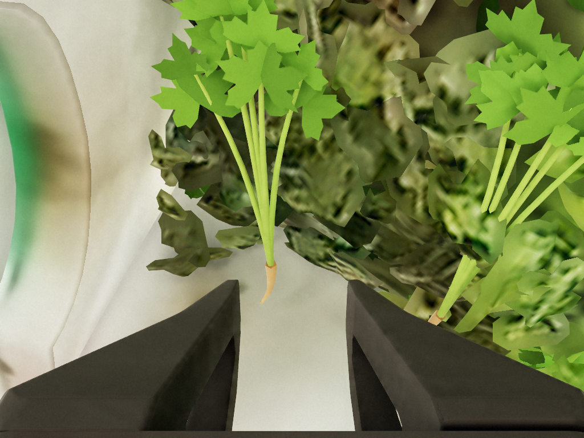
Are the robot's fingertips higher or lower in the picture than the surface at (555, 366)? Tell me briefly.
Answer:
The robot's fingertips are higher in the picture.
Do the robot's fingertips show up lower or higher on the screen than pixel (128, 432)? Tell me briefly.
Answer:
The robot's fingertips are higher in the picture.
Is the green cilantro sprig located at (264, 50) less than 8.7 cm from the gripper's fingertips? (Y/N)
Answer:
Y
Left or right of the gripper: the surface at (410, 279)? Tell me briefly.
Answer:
Right for the surface at (410, 279).
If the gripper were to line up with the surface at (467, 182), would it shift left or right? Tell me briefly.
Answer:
Right, judging by the image.
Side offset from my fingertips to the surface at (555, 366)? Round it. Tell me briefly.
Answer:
10 cm to the right, roughly.
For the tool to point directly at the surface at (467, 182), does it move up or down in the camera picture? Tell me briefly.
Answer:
Needs to go up.
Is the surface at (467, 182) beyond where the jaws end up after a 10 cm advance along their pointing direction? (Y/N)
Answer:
N
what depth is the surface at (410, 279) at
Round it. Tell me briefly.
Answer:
23 cm from the camera.
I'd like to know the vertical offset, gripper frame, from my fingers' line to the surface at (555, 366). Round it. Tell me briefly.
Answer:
6 cm down in the tool frame.
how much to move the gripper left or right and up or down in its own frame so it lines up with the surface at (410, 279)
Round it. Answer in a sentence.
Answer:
To center the surface at (410, 279) on the tool axis, the gripper moves 4 cm to the right and 4 cm down.
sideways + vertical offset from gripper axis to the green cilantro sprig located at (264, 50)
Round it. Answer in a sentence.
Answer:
Move the gripper 1 cm to the left and 5 cm up.
